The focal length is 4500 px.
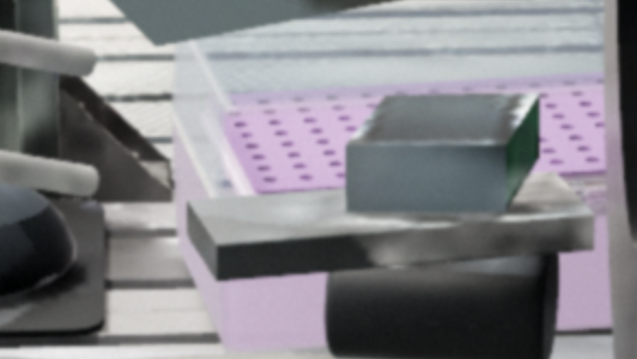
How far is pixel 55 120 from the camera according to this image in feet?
3.973

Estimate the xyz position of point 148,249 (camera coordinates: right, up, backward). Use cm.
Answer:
(-4.5, -1.8, -118.5)

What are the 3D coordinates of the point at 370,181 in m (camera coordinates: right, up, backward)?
(0.010, 0.000, -0.888)

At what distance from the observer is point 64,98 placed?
1.212 m

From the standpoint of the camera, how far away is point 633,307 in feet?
3.007

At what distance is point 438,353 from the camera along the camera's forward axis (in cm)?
96.1

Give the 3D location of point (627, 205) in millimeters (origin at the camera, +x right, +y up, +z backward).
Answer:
(64, -5, -932)

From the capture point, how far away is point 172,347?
111.6 centimetres

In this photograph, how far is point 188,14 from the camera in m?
0.893

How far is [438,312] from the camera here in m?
0.955

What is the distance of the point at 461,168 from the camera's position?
88.8 centimetres

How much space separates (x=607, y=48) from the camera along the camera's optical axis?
3.297 ft

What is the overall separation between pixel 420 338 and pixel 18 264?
0.203m

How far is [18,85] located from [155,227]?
0.175ft
